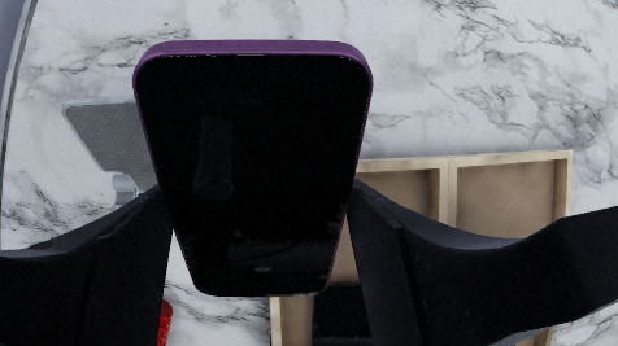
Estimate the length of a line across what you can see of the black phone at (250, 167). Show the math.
Physical size ≈ 7.0 cm
Endpoints: (153, 167), (356, 167)
Size in pixels = 356 − 153 = 203 px
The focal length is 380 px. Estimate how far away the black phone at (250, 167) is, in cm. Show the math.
Distance = focal length × physical size ÷ size in pixels = 380 × 7.0 ÷ 203 = 13.1 cm
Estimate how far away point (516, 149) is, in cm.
31.8
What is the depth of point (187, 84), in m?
0.102
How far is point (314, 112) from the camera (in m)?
0.111
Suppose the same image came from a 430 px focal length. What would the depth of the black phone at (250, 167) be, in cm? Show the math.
Distance = focal length × physical size ÷ size in pixels = 430 × 7.0 ÷ 203 = 14.8 cm
